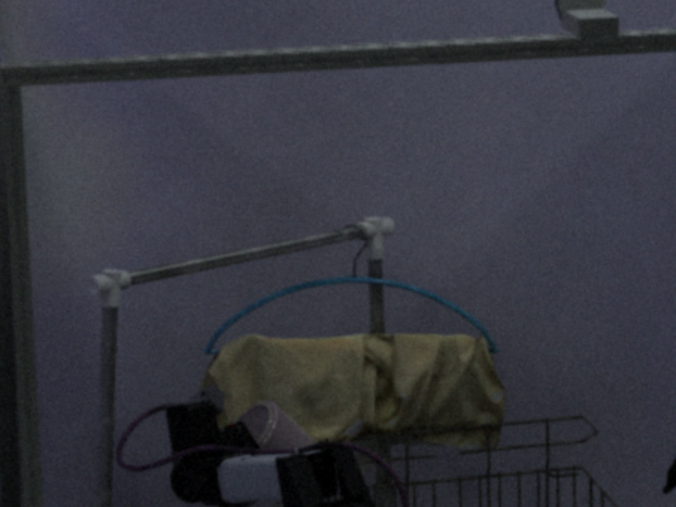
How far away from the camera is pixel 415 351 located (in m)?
3.916

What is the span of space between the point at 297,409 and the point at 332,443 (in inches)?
27.91

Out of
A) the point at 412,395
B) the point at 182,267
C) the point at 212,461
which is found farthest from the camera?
the point at 412,395

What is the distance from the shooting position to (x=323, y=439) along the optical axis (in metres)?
3.920

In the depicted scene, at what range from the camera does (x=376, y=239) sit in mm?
3907

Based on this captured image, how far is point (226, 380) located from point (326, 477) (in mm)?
666

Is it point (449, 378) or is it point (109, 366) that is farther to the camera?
point (449, 378)

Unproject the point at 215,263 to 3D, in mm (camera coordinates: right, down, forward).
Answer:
(-165, 13, 3705)

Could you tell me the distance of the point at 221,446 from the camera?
3.391 m

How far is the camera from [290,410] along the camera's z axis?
3925mm

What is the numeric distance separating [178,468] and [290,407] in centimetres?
46.0

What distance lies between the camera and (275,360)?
3.916m

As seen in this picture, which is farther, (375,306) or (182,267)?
(375,306)

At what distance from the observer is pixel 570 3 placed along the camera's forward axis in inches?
119.24

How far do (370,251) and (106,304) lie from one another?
48.0 centimetres

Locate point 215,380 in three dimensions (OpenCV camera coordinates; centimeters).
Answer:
(-17.7, 18.4, 396.3)

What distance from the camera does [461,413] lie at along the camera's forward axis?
394.9 cm
